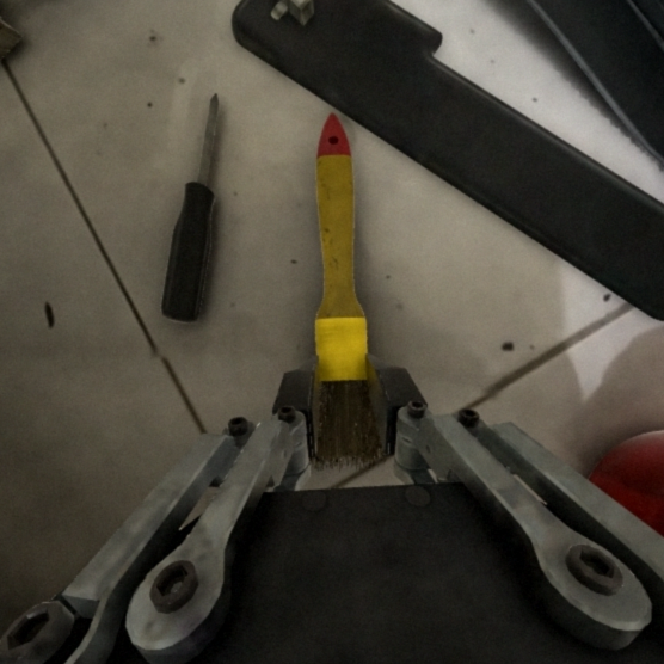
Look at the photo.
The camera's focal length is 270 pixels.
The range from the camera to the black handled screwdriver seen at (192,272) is 15.6 centimeters.
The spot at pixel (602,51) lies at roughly 19.4 centimeters from the camera.
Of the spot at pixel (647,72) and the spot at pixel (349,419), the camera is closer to the spot at pixel (349,419).
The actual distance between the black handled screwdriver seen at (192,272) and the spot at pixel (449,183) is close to 16.4 centimeters.
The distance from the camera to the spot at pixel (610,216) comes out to 17.3 centimeters.
